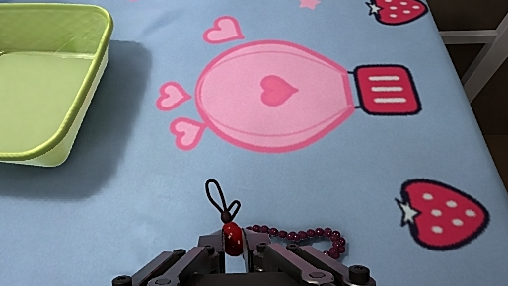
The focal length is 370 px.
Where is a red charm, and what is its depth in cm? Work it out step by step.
Position in the image: (226, 217)
Edge pixels: (218, 183), (241, 254)
Span in pixels = √((241 − 218)² + (254 − 183)²) = 75 px
Real span ≈ 4.7 cm
Distance from the camera = focal length × real span ÷ span in pixels = 370 × 4.7 ÷ 75 = 23.2 cm
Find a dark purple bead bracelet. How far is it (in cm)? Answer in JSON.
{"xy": [339, 250], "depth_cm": 27.5}
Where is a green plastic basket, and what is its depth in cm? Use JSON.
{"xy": [30, 113], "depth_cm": 37.2}
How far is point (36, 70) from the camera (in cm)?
40.6
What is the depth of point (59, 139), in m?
0.29
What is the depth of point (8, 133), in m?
0.36
